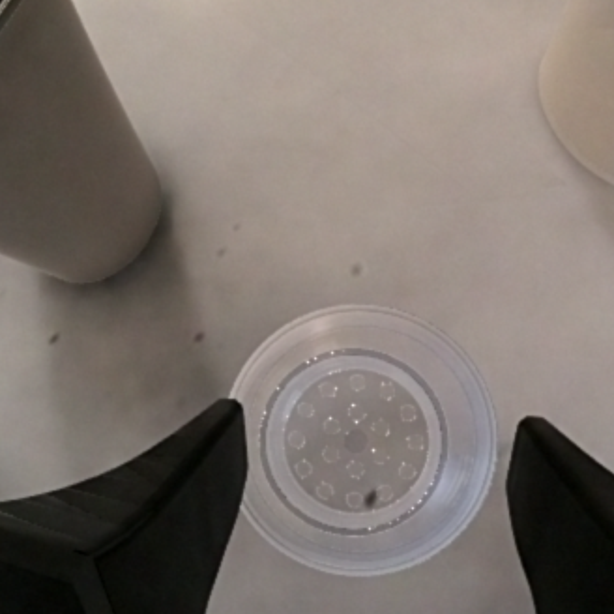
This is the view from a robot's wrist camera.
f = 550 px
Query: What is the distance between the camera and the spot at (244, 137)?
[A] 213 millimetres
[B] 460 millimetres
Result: [A]
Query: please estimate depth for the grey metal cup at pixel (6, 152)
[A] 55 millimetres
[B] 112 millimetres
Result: [B]
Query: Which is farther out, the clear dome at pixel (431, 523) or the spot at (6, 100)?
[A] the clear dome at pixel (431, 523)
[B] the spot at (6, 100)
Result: [A]
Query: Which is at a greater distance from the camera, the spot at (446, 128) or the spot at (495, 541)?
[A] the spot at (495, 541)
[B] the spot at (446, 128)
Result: [B]
